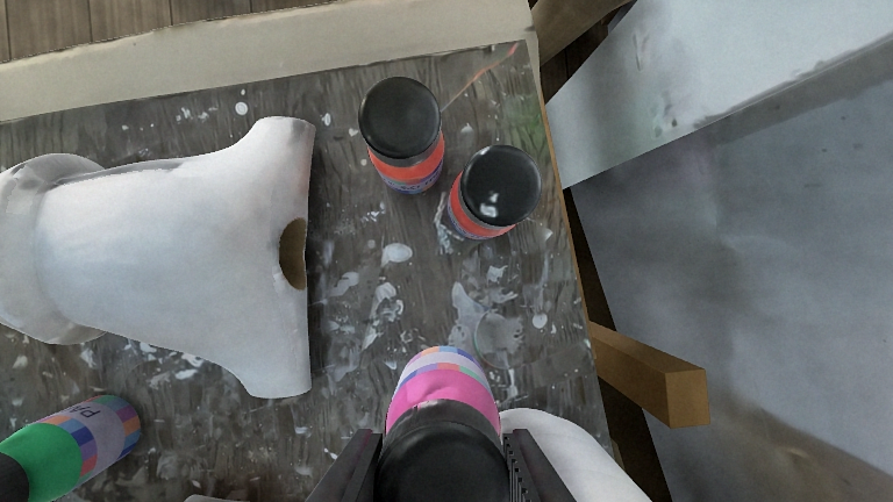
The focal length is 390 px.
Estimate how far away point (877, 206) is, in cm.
33.6
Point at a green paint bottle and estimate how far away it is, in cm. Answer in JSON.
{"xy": [76, 457], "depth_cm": 19.6}
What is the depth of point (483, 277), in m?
0.249
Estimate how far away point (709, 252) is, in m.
0.562
